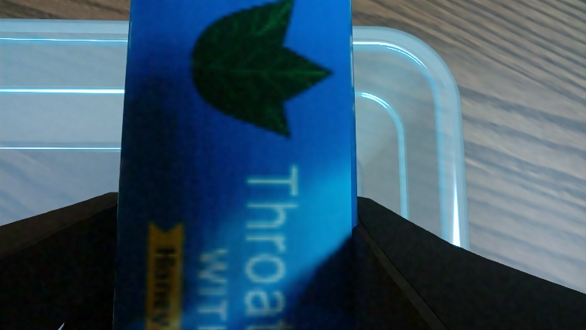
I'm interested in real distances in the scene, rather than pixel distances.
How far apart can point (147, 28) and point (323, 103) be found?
21 mm

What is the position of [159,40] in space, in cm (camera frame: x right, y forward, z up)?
(-1.5, 7.1, 1.4)

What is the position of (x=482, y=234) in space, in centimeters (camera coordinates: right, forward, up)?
(7.3, 24.7, -2.7)

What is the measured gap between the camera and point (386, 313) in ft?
0.157

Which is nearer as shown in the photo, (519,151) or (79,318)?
(79,318)

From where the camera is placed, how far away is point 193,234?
68mm

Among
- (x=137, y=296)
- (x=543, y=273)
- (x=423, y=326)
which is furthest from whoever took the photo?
(x=543, y=273)

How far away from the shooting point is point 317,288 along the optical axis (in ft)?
0.225

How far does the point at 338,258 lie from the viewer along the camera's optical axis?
0.069 meters

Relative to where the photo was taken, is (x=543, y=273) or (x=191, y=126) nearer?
(x=191, y=126)

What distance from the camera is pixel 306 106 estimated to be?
0.071 metres

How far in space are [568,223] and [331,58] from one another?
0.680ft

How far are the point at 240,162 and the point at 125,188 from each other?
0.013 meters

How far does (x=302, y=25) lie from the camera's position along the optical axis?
0.073 m

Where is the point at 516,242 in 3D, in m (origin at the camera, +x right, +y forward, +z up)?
(0.086, 0.247, -0.030)

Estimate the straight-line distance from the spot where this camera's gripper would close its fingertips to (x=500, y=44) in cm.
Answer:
20.0

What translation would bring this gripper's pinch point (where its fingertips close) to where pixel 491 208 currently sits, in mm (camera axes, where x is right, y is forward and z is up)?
(85, 156, -6)

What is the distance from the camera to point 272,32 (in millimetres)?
72

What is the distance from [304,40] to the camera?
72 millimetres

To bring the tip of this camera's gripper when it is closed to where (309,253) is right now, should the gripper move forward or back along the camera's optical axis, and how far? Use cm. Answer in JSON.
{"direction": "back", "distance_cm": 2.5}

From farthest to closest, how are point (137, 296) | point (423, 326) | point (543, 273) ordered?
point (543, 273) > point (137, 296) > point (423, 326)

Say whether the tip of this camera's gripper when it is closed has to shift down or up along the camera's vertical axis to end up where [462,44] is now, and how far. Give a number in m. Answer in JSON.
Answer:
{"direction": "up", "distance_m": 0.059}

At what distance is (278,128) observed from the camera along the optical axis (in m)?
0.071

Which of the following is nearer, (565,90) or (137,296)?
(137,296)

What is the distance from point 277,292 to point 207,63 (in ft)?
0.086
